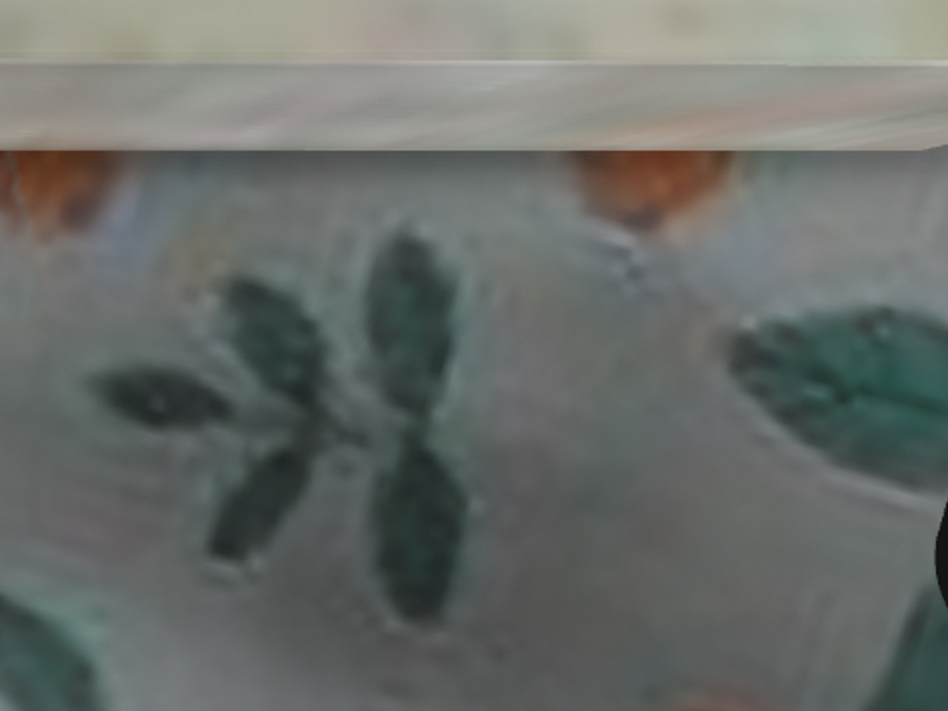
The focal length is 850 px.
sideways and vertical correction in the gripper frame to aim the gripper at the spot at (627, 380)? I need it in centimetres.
3.5 centimetres to the right / 2.1 centimetres down.
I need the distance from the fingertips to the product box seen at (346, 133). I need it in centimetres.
5.2 centimetres.
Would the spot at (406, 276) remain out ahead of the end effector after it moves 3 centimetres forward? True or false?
True.
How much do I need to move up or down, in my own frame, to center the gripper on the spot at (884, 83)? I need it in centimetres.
2.6 centimetres up.
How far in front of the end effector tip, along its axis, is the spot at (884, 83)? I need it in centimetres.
2.3 centimetres.
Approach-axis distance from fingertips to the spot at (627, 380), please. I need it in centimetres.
5.3 centimetres.
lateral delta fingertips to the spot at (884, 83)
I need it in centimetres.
4.7 centimetres to the right.
